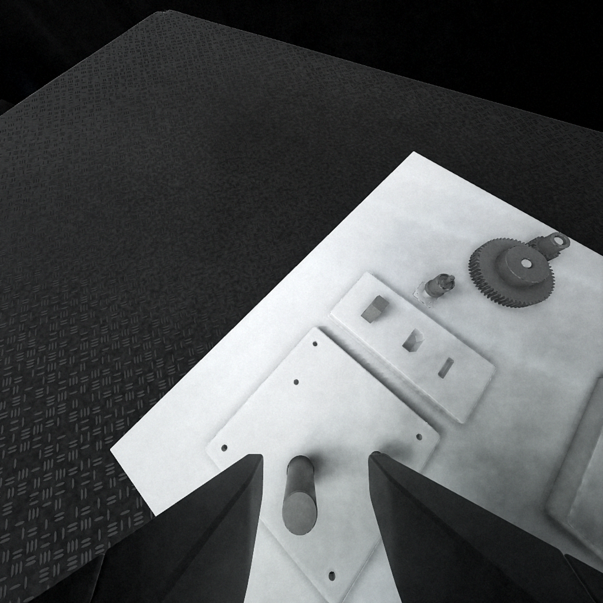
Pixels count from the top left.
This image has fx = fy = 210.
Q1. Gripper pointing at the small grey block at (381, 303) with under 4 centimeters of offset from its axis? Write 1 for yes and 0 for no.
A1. 0

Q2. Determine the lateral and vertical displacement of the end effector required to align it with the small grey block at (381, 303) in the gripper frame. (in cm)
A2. 5.4 right, 5.8 up

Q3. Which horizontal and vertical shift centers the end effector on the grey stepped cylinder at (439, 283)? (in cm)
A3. 9.9 right, 7.4 up

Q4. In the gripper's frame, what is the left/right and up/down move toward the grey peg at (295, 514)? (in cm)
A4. 0.7 left, 4.2 down

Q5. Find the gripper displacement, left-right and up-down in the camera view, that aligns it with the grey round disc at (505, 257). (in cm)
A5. 16.0 right, 9.7 up

